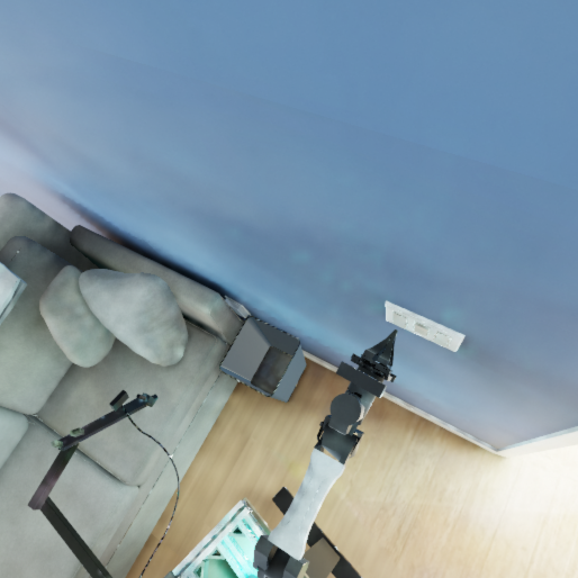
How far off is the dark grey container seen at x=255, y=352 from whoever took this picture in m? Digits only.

2.10

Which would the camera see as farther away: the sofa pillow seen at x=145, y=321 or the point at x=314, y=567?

sofa pillow seen at x=145, y=321

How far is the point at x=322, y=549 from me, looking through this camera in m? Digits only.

1.59

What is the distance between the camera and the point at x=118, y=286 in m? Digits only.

1.64

